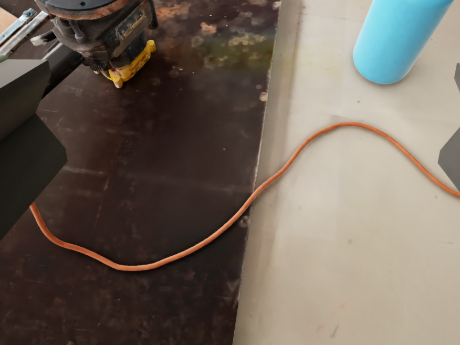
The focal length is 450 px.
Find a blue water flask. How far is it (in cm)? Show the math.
Pixel: (398, 24)
Edge pixels: (370, 5), (434, 31)
Size in the image = sqrt((434 - 370)^2 + (31 - 5)^2) = 69 px
Real size: about 10.8 cm
Depth = focal length * real size / size in the image = 450 * 10.8 / 69 = 70.4 cm
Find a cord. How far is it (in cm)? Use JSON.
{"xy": [430, 176], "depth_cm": 78.2}
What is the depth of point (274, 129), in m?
0.81
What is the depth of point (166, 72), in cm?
81.7
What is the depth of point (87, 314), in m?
0.66
